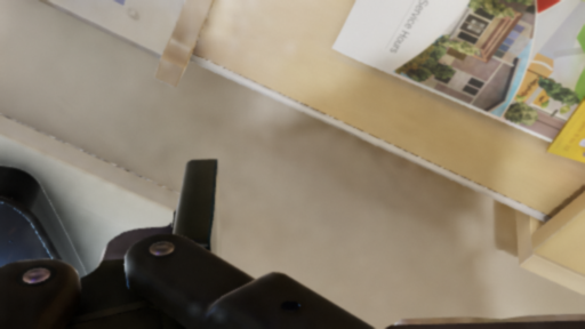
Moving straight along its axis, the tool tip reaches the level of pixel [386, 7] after 31.4 centimeters.
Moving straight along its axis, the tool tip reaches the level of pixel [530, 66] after 30.4 centimeters.
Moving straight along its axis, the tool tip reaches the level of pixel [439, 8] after 30.5 centimeters.
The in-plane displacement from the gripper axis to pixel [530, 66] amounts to 15.2 centimeters to the right and 6.4 centimeters down.
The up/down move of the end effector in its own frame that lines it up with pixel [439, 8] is 2.3 centimeters down.
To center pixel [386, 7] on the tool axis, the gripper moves 5.1 centimeters to the right and 2.4 centimeters down.
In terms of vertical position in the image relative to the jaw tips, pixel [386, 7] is further up.
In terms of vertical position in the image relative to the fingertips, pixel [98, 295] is further down.
